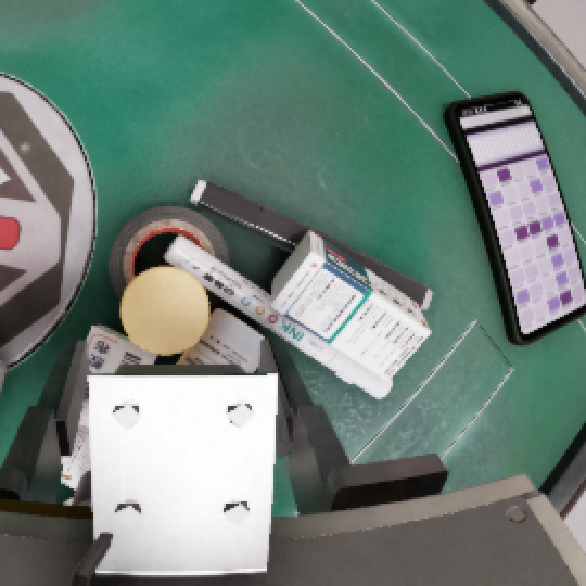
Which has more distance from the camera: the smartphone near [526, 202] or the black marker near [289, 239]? smartphone
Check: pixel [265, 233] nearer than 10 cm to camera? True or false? False
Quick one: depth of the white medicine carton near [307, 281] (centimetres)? 24.3
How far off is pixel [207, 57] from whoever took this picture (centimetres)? 28.3
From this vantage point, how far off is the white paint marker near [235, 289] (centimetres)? 24.8
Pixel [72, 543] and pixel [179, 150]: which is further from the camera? pixel [179, 150]
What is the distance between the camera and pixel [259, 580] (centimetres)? 7.4
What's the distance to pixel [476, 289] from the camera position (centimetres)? 31.7
